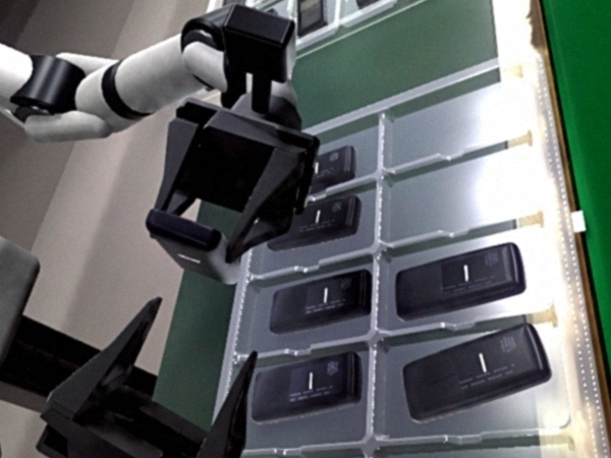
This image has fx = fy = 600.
which of the spot at (26,262) and the black phone at (299,305) does the camera see from farther away
The spot at (26,262) is further.
Estimate the real-world distance between the black phone at (299,305) and the spot at (26,262). In millimeters, please.
My estimate is 428 millimeters.
camera-to-spot at (191,92) minus camera-to-spot at (276,136) in millimeters?
The spot at (191,92) is 181 millimeters farther back.
In this picture, how far from the camera is the spot at (179,452) in millimeters?
Around 398 millimeters.
Please report the distance between the lens and the spot at (314,388). In millimeters, please.
Depth: 505 millimeters.
Find the distance between the spot at (542,19) and the spot at (179,452). In millimeters, please.
Just about 523 millimeters.
How far off is the spot at (433,13) from whoever took this picture in millimeters?
Depth: 701 millimeters.
how far between the spot at (433,13) and the spot at (191,92)
In millimeters, please.
approx 310 millimeters
